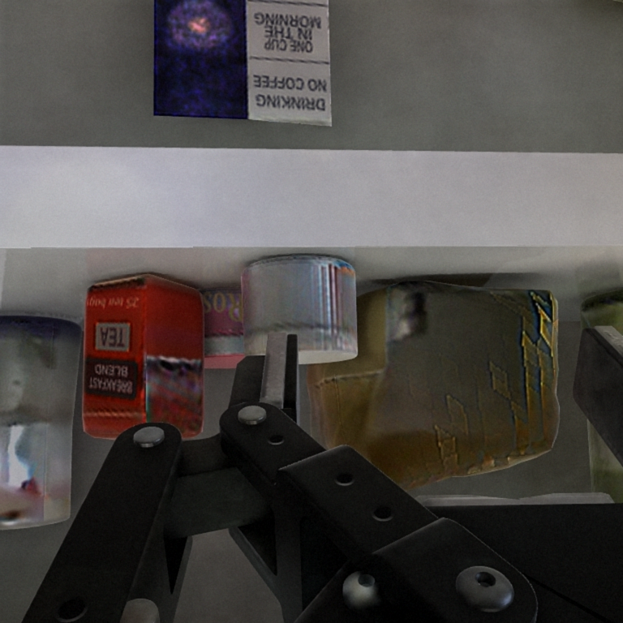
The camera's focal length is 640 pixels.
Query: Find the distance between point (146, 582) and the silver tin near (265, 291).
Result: 6.5 in.
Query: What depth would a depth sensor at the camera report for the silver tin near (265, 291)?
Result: 9.8 in.
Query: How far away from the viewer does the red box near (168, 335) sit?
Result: 10.7 in.
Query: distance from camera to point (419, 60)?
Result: 19.2 in.
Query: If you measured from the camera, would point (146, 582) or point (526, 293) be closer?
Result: Point (146, 582).
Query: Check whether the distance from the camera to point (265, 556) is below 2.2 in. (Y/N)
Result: N.
